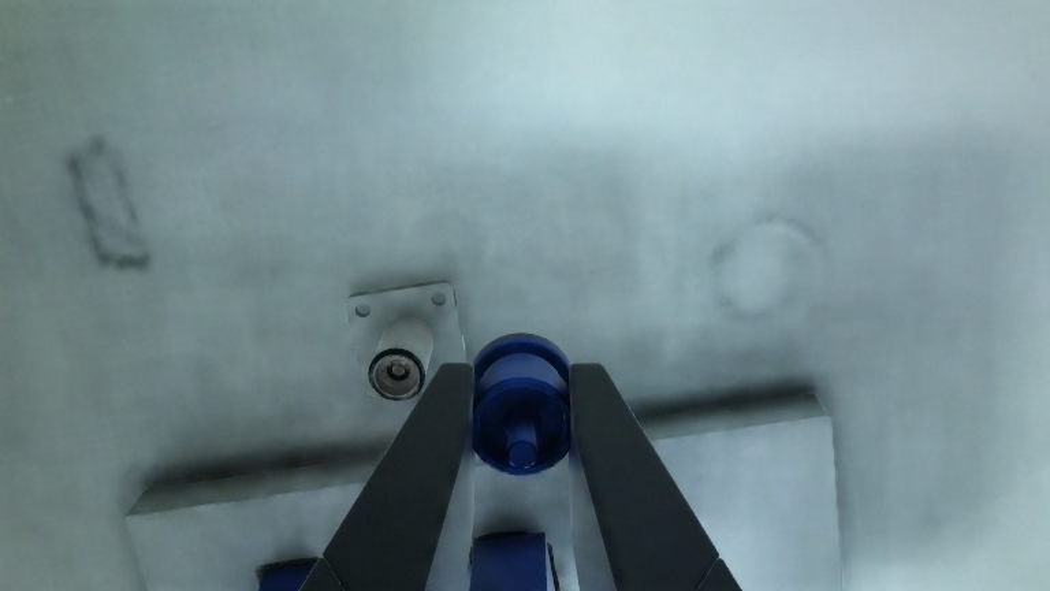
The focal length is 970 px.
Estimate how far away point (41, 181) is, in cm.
15.1
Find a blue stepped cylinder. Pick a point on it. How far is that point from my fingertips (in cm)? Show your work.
Where the fingertips would meet: at (513, 389), depth ≈ 12.6 cm
Blue stepped cylinder: at (521, 420), depth ≈ 11.7 cm
Ahead = object depth - fingertip depth = 11.7 - 12.6 = -0.9 cm
Right of the fingertips ≈ 0.1 cm
Down from the fingertips ≈ 0.3 cm
Distance = √(ahead² + right² + down²) = √((-0.9)² + 0.1² + 0.3²) = 1.0 cm
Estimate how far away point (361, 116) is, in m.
0.148
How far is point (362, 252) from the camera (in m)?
0.154
